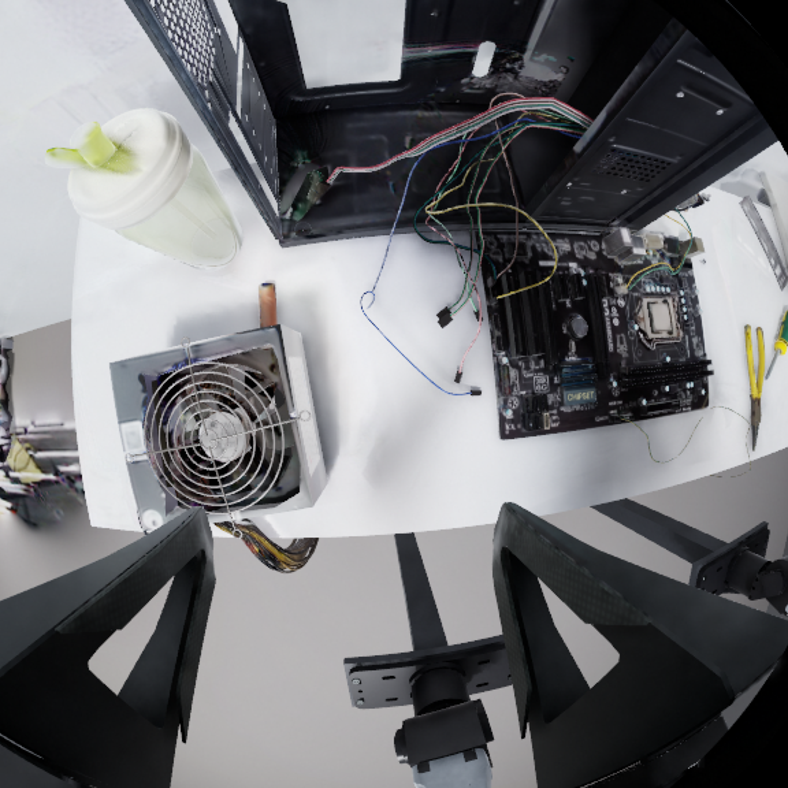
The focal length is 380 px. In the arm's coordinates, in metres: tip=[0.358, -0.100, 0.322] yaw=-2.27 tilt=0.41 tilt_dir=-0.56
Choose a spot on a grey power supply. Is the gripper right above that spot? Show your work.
Grey power supply: at (257, 405)
Spot straight below the gripper: (363, 428)
Offset right in the picture ~ -0.082 m
Offset up in the picture ~ 0.025 m
Picture right, in the arm's axes = (cos(yaw), sin(yaw)) = (cos(-2.27), sin(-2.27)) = (-0.644, -0.765)
Picture up, in the arm's axes = (-sin(yaw), cos(yaw)) = (0.765, -0.644)
Move = offset right * picture right + offset up * picture up = -0.082 * (-0.644, -0.765) + 0.025 * (0.765, -0.644) = (0.072, 0.047) m
Target = tip + move = (0.358, -0.100) + (0.072, 0.047) = (0.430, -0.053) m
Distance to move = sqrt(0.072**2 + 0.047**2) = 0.086 m
Lined up (within 0.02 m)? 0.086 >= 0.02, so no
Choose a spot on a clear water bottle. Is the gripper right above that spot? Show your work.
Clear water bottle: at (205, 214)
Spot straight below the gripper: (363, 428)
Offset right in the picture ~ -0.115 m
Offset up in the picture ~ 0.171 m
Picture right, in the arm's axes = (cos(yaw), sin(yaw)) = (cos(-2.27), sin(-2.27)) = (-0.644, -0.765)
Picture up, in the arm's axes = (-sin(yaw), cos(yaw)) = (0.765, -0.644)
Move = offset right * picture right + offset up * picture up = -0.115 * (-0.644, -0.765) + 0.171 * (0.765, -0.644) = (0.205, -0.022) m
Target = tip + move = (0.358, -0.100) + (0.205, -0.022) = (0.563, -0.122) m
Distance to move = sqrt(0.205**2 + (-0.022)**2) = 0.206 m
Lined up (within 0.02 m)? 0.206 >= 0.02, so no
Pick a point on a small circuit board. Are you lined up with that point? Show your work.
Small circuit board: at (307, 199)
Spot straight below the gripper: (363, 428)
Offset right in the picture ~ -0.053 m
Offset up in the picture ~ 0.230 m
Picture right, in the arm's axes = (cos(yaw), sin(yaw)) = (cos(-2.27), sin(-2.27)) = (-0.644, -0.765)
Picture up, in the arm's axes = (-sin(yaw), cos(yaw)) = (0.765, -0.644)
Move = offset right * picture right + offset up * picture up = -0.053 * (-0.644, -0.765) + 0.230 * (0.765, -0.644) = (0.210, -0.108) m
Target = tip + move = (0.358, -0.100) + (0.210, -0.108) = (0.568, -0.208) m
Distance to move = sqrt(0.210**2 + (-0.108)**2) = 0.236 m
Lined up (within 0.02 m)? 0.236 >= 0.02, so no
